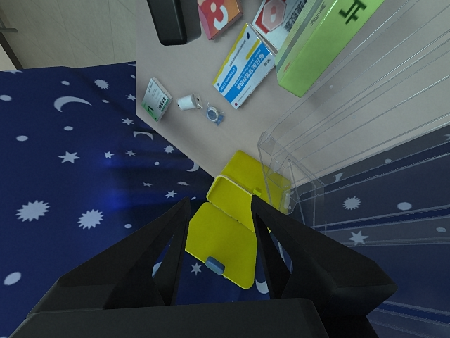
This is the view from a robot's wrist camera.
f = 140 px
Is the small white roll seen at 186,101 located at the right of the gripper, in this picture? No
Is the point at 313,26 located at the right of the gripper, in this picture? Yes
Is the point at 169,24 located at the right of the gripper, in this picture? No
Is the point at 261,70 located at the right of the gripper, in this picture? Yes
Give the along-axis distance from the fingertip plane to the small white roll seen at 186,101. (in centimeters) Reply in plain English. The along-axis distance from the fingertips to the small white roll seen at 186,101 works out to 33.6 centimeters.
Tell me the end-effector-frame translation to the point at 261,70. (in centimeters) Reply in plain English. In the tool frame, the offset from the fingertips to the point at 261,70 is 8.4 centimeters right, 11.9 centimeters up and 23.1 centimeters forward.
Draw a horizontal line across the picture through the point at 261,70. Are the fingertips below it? Yes.
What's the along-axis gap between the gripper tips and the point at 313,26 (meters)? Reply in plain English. The approach-axis offset between the TCP and the point at 313,26 is 0.016 meters.
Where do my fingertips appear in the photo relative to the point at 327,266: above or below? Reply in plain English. The fingertips appear above the point at 327,266 in the photo.
